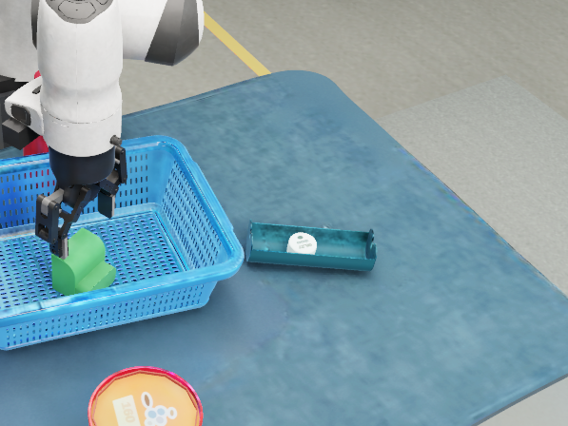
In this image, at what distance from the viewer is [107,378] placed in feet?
2.934

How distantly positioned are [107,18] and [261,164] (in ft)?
1.792

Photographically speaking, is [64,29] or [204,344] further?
[204,344]

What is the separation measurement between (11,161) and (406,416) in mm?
598

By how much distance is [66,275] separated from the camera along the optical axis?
1096mm

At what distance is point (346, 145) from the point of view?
4.807 feet

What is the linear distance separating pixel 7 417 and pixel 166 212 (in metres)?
0.388

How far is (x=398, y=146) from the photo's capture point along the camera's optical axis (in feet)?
4.869

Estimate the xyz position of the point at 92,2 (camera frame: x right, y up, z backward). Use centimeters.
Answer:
(-18.5, 20.3, -87.0)

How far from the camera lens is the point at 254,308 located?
3.840 ft

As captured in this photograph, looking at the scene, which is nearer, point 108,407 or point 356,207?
point 108,407

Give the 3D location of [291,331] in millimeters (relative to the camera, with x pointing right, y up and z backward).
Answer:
(10, -154, -1152)

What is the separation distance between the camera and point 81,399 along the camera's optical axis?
3.338 feet

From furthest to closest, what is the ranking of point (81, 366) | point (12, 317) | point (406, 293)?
point (406, 293) → point (81, 366) → point (12, 317)

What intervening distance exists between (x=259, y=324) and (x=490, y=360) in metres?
0.305

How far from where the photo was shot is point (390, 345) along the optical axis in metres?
1.164

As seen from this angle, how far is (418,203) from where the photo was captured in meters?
1.385
